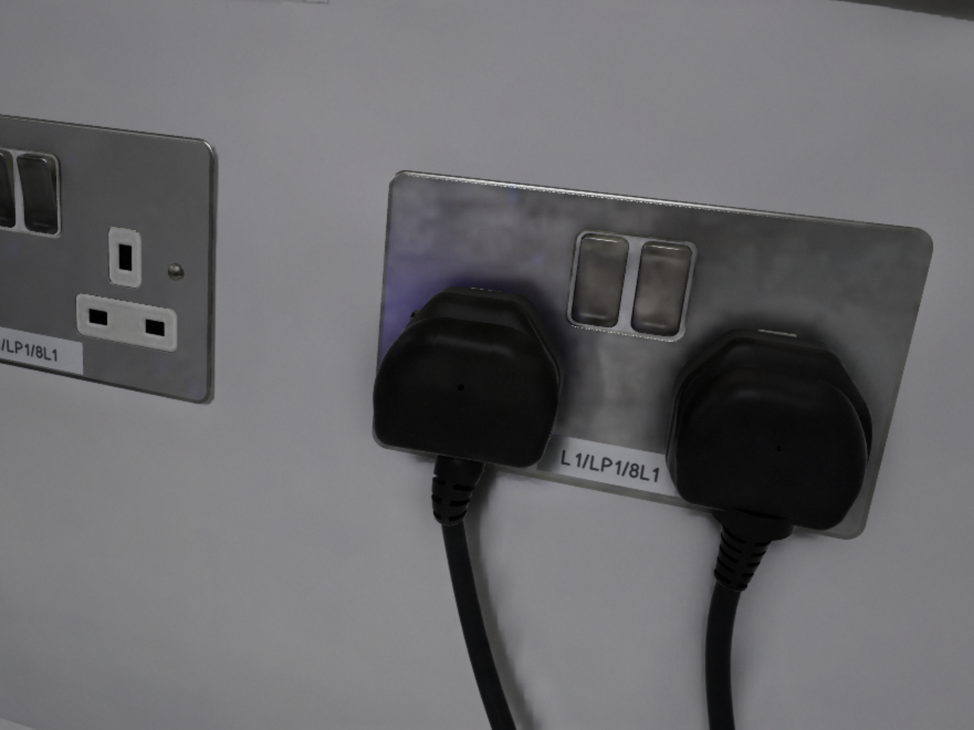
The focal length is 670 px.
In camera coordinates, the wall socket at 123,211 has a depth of 21.9cm.
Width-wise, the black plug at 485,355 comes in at 5.3cm.
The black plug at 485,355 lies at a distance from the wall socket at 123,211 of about 13.4cm.
